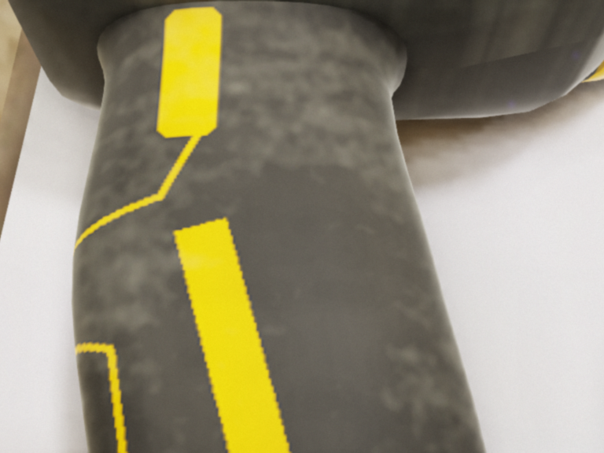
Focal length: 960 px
Does the gap between the lens and the surface at <212, 292> exceed 10 in? (yes/no)
Answer: no
Does the gap between the lens and the surface at <173, 250> exceed 9 in? (yes/no)
Answer: no
Does the gap between the lens and the surface at <564, 7> exceed 2 in? (yes/no)
Answer: yes
Does the gap between the lens and the surface at <530, 403> exceed 9.6 in? (yes/no)
Answer: no
Does the gap between the lens and the surface at <271, 31> exceed 8.6 in? (yes/no)
Answer: no
Does the gap between the lens and the surface at <438, 217> exceed 3 in? (yes/no)
Answer: yes
Tell me the distance from the viewpoint to the surface at <550, 9>.
Answer: Roughly 5.1 in from the viewpoint.
Measure the straight-line distance from the surface at <550, 9> to the surface at <212, 292>.
Answer: Around 2.4 in.
